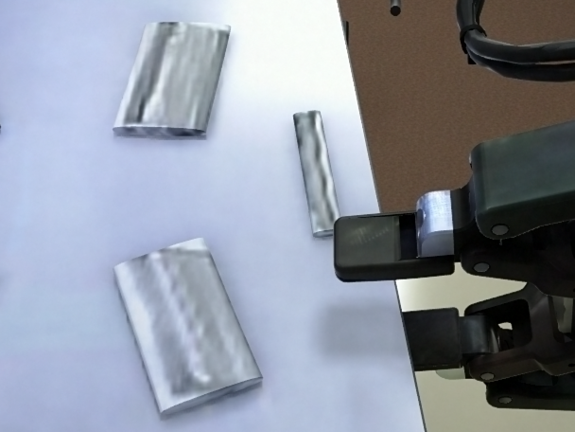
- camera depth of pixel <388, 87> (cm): 148.9
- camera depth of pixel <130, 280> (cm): 36.3
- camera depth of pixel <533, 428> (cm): 115.1
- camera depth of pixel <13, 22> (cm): 46.1
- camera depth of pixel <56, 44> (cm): 45.0
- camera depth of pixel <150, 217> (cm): 38.6
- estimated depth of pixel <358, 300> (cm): 35.6
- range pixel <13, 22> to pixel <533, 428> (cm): 85.4
